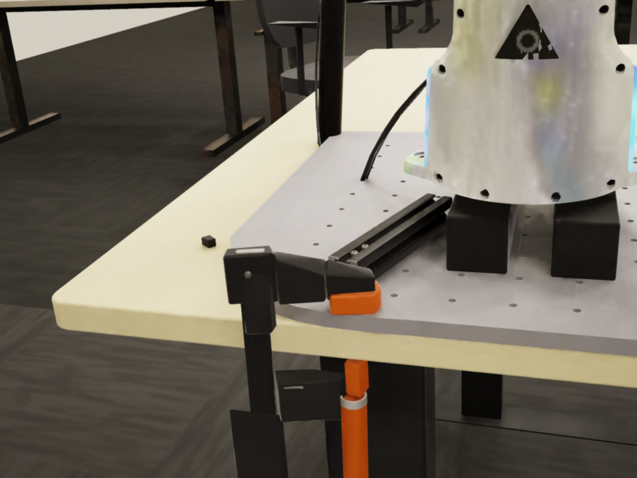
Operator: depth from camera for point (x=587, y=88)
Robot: Its depth is about 21.2 inches.
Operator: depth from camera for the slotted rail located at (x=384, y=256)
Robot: Its depth is about 24.3 inches.
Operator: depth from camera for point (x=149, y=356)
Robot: Its depth is about 81.8 inches.
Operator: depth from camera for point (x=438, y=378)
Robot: Its depth is about 74.8 inches.
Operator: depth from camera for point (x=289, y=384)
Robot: Its depth is about 22.4 inches.
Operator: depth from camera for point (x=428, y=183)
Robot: Its depth is about 31.4 inches.
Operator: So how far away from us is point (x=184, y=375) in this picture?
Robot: The camera is 78.0 inches from point (x=184, y=375).
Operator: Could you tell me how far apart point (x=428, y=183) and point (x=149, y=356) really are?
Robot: 56.7 inches or so.
